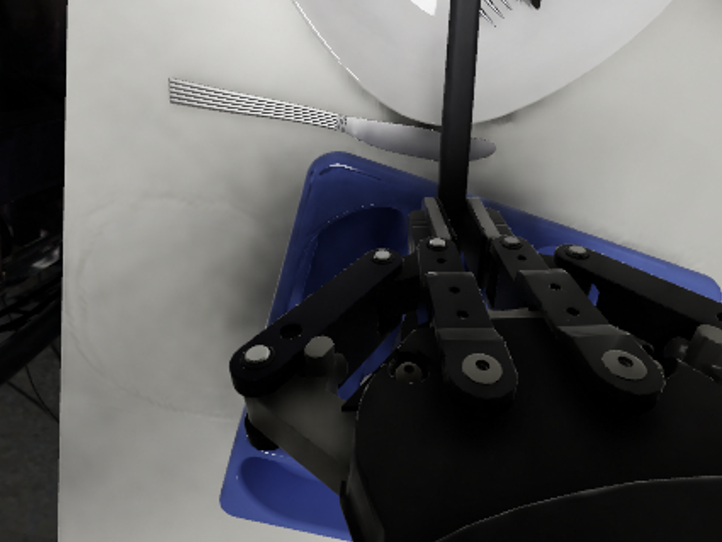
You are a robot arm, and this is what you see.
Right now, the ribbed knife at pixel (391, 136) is 4.2 inches from the gripper tips.
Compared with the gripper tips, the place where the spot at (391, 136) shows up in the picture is higher.
